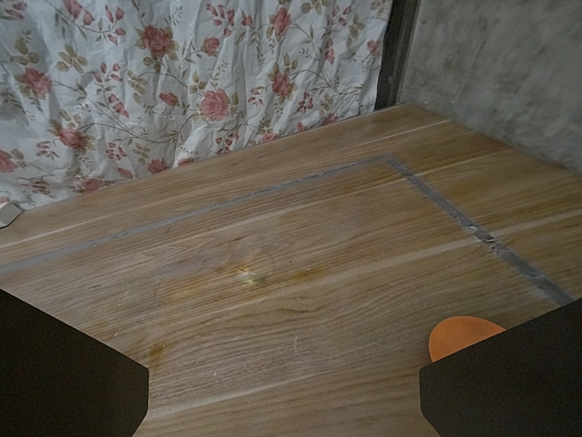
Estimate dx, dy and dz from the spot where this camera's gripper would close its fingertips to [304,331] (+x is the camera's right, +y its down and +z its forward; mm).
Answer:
(16, 105, 233)

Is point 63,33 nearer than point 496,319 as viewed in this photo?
No

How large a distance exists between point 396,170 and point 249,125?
43.6cm

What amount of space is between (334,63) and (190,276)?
0.674 meters

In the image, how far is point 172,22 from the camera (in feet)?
1.510

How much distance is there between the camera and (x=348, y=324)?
0.294 meters

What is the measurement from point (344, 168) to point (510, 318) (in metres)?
0.371

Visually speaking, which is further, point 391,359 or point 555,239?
point 555,239

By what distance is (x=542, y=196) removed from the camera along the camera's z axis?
40.9cm

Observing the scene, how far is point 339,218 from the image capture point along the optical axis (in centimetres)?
42.5

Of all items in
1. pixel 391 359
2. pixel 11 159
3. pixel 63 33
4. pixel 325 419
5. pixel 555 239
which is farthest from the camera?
pixel 11 159

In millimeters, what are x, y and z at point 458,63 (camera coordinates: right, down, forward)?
(399, -382, 578)

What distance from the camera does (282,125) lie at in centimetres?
68.6

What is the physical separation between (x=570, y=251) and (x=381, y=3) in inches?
25.86

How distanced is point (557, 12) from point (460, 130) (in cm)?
21.4

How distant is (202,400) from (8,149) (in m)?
0.765

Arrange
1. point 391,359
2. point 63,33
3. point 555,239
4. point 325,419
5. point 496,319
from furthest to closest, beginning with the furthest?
point 63,33
point 555,239
point 496,319
point 391,359
point 325,419

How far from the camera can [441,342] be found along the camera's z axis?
0.747 ft

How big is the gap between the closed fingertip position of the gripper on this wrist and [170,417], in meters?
0.297

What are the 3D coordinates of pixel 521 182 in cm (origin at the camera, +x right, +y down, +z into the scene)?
(40.3, -6.5, 43.6)

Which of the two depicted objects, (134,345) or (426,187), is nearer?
(134,345)

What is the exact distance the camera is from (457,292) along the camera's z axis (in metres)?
0.312

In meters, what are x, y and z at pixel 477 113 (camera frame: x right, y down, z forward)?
(0.434, -0.252, 0.571)

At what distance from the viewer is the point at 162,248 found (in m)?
0.424

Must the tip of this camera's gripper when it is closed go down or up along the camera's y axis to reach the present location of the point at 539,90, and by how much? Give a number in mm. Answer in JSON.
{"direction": "up", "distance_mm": 284}

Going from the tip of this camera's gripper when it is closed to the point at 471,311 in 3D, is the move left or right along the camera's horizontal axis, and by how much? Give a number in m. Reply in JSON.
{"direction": "right", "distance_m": 0.220}

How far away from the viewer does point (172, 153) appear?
0.644m
